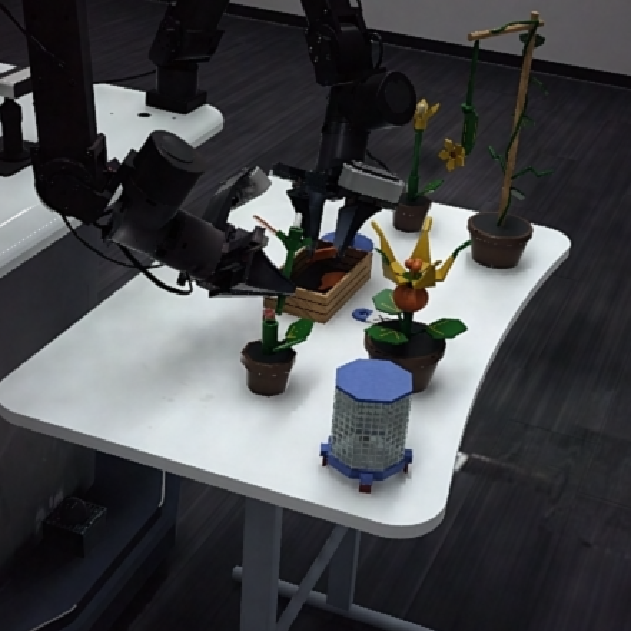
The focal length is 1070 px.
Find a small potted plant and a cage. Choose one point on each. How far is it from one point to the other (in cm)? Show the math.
Small potted plant: at (278, 361), depth ≈ 108.0 cm
Cage: at (361, 414), depth ≈ 93.7 cm
Difference in the image plane ≈ 9.3 cm
Depth difference = 108.0 - 93.7 = 14.3 cm
Straight-line distance = √(difference in the image plane² + depth difference²) = √(9.3² + 14.3²) = 17.1 cm
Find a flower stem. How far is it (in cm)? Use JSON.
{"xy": [294, 243], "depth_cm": 114.8}
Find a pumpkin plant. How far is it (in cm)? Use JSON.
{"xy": [399, 344], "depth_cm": 106.7}
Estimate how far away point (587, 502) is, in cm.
206.8
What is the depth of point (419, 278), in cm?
104.8
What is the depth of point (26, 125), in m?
1.47
